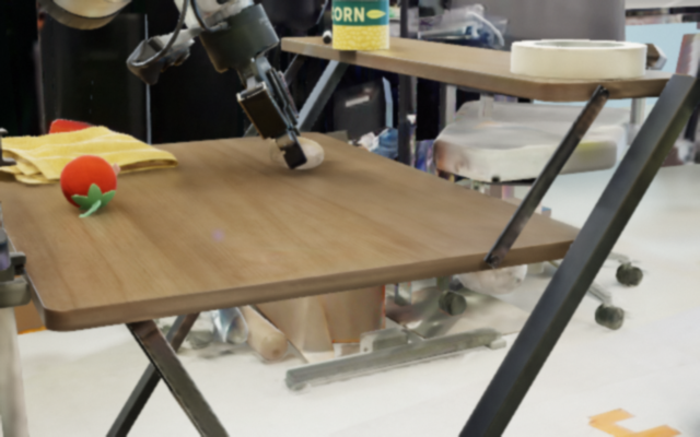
Query: how wide the red tomato seen at <98, 189> is?
Result: 2.3 inches
Query: The white tape roll seen at <540, 55> is how far from the camera?
Result: 33.8 inches
Query: Would you say the red tomato seen at <98, 189> or the potato seen at <312, 155> is farther from the camera?
Result: the potato
